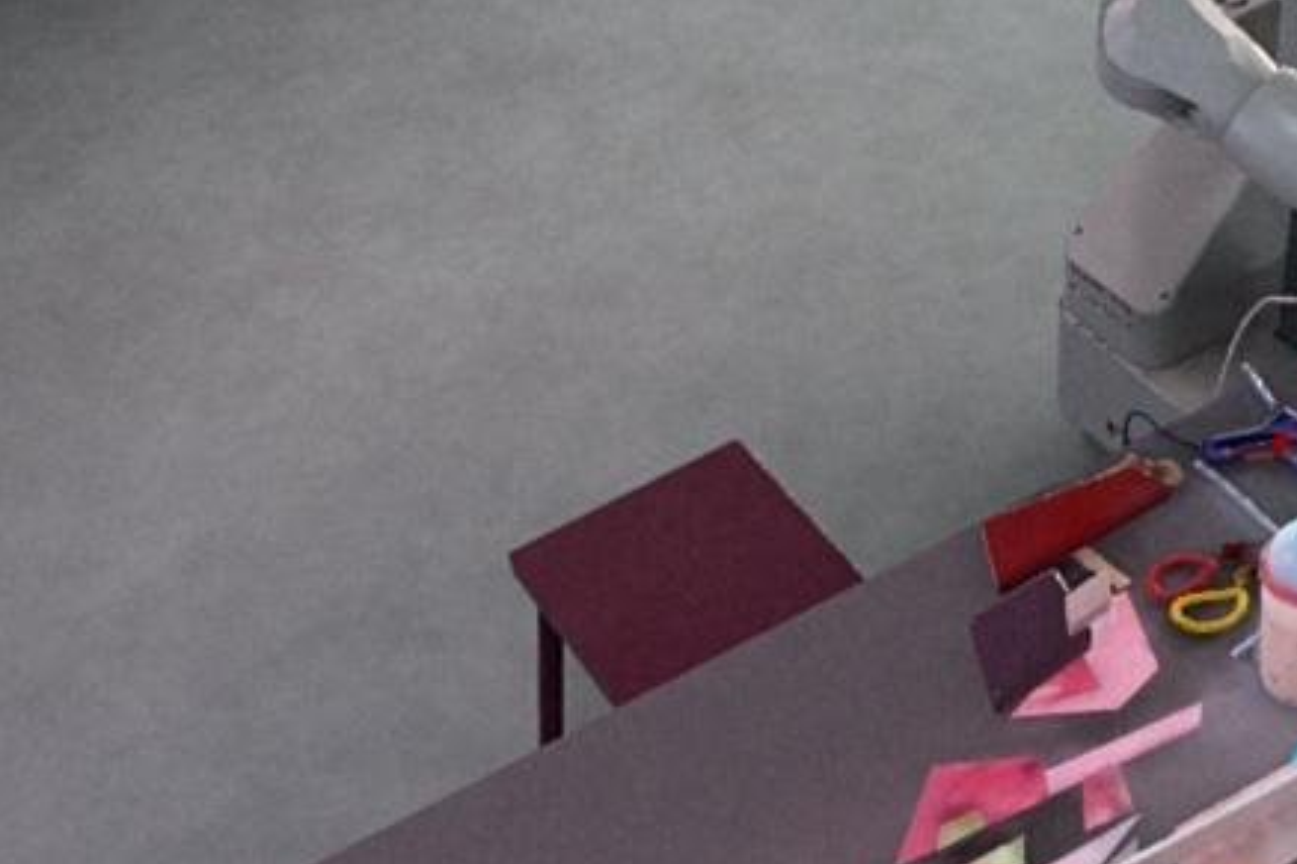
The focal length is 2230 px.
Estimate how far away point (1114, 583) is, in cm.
225.6
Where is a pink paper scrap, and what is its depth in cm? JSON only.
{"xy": [954, 785], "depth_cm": 214.2}
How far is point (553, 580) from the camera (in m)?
2.785
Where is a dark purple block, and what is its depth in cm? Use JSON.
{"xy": [1025, 654], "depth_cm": 218.4}
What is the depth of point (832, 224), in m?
3.795
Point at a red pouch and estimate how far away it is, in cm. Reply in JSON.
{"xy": [1019, 535], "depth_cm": 229.5}
